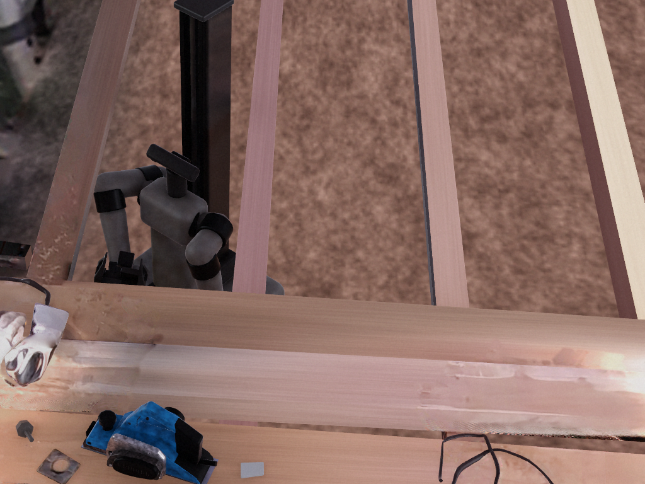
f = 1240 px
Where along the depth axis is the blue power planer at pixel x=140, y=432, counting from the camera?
around 2.57 m
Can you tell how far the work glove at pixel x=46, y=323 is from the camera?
around 2.76 m
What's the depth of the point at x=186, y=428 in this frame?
around 2.53 m
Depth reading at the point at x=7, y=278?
around 2.96 m
